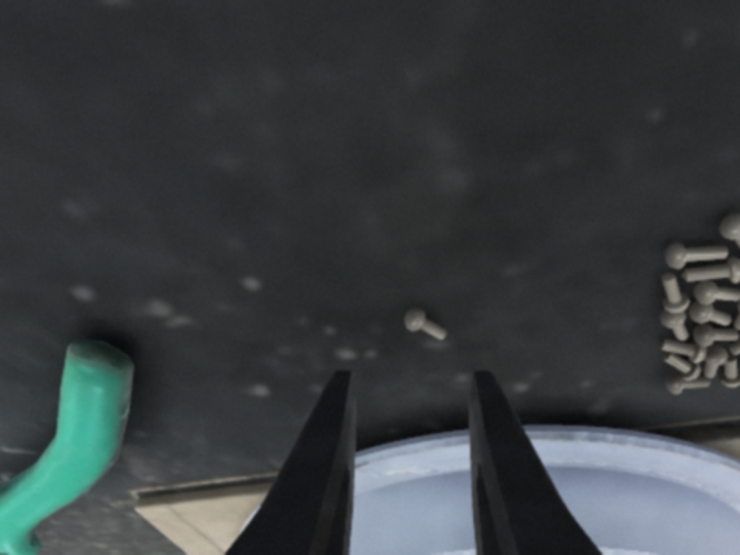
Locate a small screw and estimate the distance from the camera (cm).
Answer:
[412,318], 11.5 cm

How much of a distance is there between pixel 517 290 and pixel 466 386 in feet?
0.11

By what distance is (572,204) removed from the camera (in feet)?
0.32

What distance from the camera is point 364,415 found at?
14.6 cm

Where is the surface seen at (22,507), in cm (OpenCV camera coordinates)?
(-8.8, 5.8, 15.8)

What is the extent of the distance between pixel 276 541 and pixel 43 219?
0.07 meters

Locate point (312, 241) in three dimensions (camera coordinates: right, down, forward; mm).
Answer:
(-10, -6, 107)

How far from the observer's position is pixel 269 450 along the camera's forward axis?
160 mm

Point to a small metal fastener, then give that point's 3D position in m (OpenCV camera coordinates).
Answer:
(711, 292), at (0.062, 0.003, 0.105)

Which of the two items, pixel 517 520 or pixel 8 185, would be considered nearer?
pixel 517 520

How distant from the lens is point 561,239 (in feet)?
0.34

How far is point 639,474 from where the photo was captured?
0.467 ft

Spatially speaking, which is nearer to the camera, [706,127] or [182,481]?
[706,127]

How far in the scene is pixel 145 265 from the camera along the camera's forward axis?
0.374 feet

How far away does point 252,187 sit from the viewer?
3.93 inches

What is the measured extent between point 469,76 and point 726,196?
0.160 feet

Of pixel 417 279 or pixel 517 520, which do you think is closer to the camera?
pixel 517 520

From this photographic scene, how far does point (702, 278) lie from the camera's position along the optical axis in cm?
10.4

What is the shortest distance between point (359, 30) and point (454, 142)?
0.072 feet
